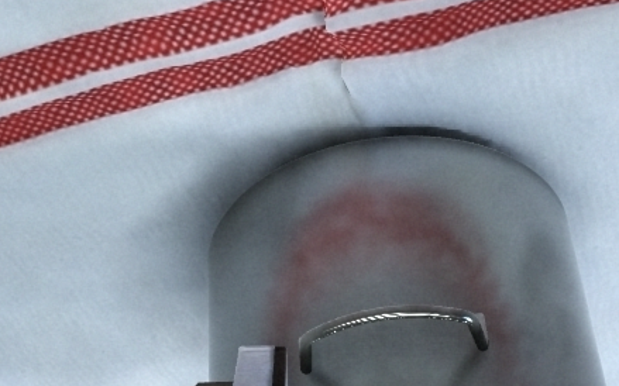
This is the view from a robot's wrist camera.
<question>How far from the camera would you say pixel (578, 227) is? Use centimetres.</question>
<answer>28.6</answer>
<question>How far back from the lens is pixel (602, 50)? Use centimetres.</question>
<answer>23.6</answer>
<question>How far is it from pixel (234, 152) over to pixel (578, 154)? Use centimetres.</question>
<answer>7.9</answer>
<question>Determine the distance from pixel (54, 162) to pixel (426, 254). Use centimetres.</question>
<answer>8.5</answer>
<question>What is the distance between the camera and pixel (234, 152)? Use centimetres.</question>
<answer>25.6</answer>
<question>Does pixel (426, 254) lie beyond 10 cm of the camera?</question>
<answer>Yes</answer>
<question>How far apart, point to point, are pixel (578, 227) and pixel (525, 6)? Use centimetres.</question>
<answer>7.8</answer>
